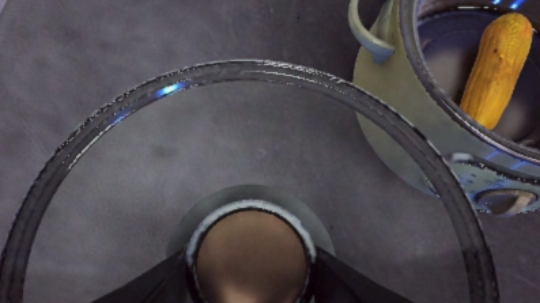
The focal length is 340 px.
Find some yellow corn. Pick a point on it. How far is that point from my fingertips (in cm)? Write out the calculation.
Where the fingertips would meet: at (250, 259), depth ≈ 13.4 cm
Yellow corn: at (494, 97), depth ≈ 30.6 cm
Ahead = object depth - fingertip depth = 30.6 - 13.4 = 17.2 cm
Right of the fingertips ≈ 21.8 cm
Down from the fingertips ≈ -10.5 cm
Total distance = √(ahead² + right² + down²) = √(17.2² + 21.8² + (-10.5)²) = 29.7 cm
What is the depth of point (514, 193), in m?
0.264
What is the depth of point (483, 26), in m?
0.370
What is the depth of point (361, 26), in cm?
27.8
